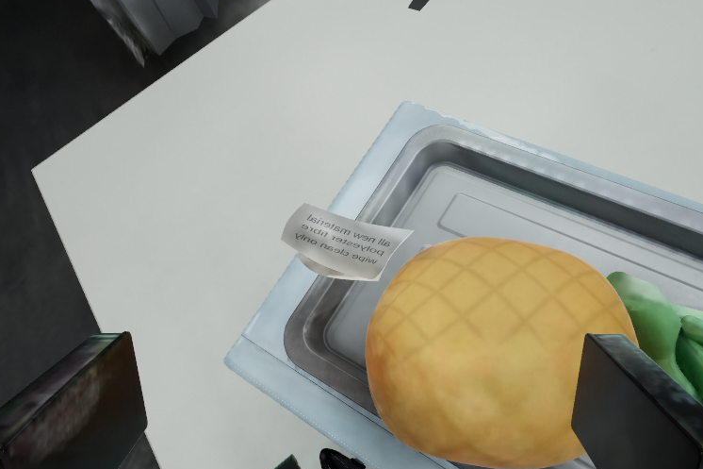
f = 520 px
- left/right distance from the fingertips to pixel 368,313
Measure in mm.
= right: 2
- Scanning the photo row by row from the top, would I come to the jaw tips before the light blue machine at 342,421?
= yes
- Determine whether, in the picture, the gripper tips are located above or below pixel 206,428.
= above
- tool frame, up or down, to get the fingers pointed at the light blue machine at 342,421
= down
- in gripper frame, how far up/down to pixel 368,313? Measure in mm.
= down: 49
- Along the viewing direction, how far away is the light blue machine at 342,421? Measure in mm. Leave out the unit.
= 241
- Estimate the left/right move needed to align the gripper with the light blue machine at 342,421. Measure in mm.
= left: 10
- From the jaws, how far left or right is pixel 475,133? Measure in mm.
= right: 58
